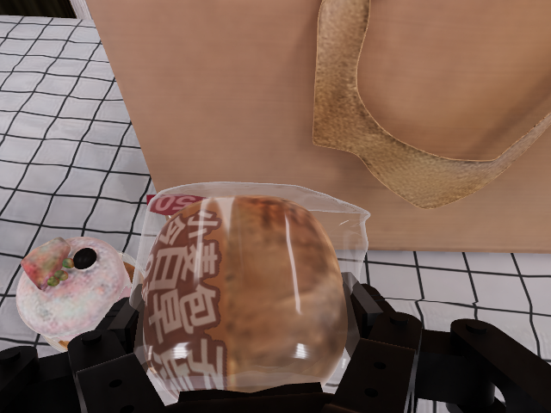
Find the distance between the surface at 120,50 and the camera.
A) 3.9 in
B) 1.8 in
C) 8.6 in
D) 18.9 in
C) 8.6 in
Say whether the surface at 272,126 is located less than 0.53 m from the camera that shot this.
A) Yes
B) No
A) Yes
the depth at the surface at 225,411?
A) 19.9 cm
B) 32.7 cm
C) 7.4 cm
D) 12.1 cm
C) 7.4 cm
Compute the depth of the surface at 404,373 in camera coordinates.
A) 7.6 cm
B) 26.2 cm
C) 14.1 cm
A) 7.6 cm
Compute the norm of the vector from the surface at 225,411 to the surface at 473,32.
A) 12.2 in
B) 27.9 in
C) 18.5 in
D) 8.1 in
D) 8.1 in
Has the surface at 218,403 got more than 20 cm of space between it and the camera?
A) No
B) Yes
A) No
